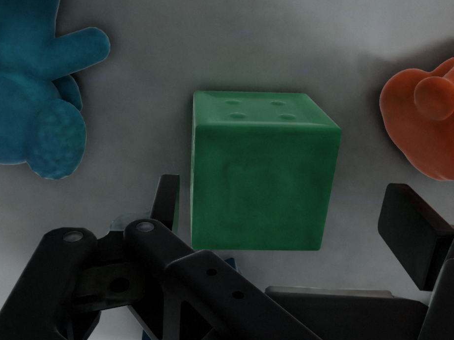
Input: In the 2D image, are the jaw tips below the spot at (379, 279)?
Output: no
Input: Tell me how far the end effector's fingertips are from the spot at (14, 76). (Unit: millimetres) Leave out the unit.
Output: 111
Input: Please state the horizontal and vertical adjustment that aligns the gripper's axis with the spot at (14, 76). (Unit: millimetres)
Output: 102 to the left; 43 up
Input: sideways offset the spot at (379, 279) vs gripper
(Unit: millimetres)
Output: 76 to the right
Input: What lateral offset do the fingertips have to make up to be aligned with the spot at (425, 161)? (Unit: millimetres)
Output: 73 to the right
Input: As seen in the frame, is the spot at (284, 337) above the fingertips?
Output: no
